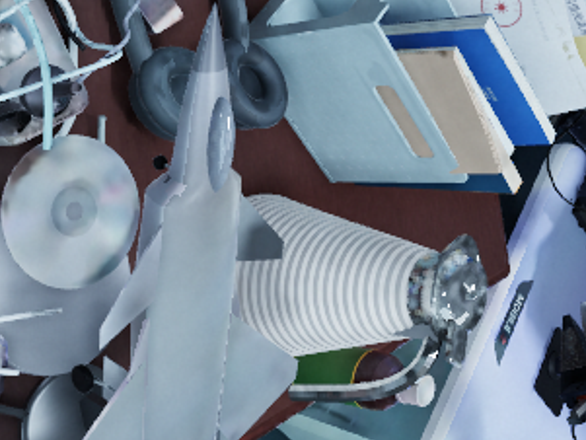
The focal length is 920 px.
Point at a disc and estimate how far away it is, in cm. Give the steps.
Position in the image: (102, 174)
Edges: (70, 134), (70, 287)
Size in the image = 287 − 134 = 153 px
Actual size ≈ 11.7 cm
Distance from the camera = focal length × actual size ÷ size in the image = 920 × 11.7 ÷ 153 = 70.4 cm
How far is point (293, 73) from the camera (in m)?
0.918
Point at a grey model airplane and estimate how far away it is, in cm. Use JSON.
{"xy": [222, 378], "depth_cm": 66.4}
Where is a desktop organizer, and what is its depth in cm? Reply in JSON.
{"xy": [326, 59], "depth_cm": 87.7}
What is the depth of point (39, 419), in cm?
74.9
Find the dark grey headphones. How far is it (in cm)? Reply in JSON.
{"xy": [269, 94], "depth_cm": 89.4}
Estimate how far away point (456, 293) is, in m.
0.759
